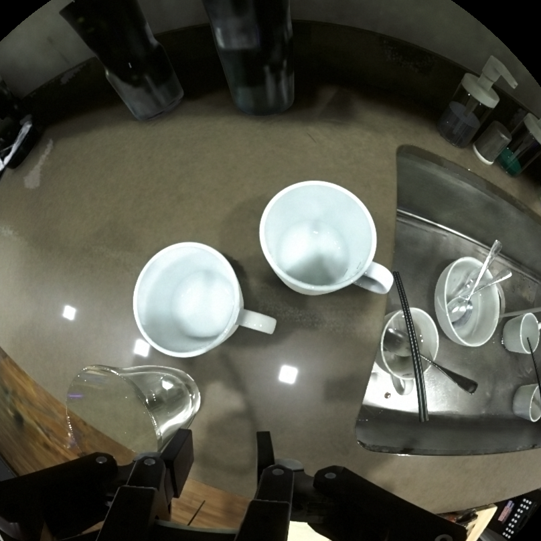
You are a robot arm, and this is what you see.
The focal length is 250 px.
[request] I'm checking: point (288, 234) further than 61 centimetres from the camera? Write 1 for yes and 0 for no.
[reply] 0
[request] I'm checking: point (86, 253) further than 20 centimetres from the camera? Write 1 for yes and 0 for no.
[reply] 1
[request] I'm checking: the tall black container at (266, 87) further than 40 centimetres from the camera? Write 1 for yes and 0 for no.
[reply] 0
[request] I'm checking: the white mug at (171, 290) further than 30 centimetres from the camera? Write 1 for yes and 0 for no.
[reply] 0
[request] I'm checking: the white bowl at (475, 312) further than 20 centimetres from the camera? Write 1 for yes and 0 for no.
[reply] 1
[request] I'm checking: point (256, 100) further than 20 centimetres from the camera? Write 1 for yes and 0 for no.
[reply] 1
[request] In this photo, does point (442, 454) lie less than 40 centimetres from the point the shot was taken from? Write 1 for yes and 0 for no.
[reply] 1
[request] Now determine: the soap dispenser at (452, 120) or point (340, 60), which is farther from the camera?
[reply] point (340, 60)
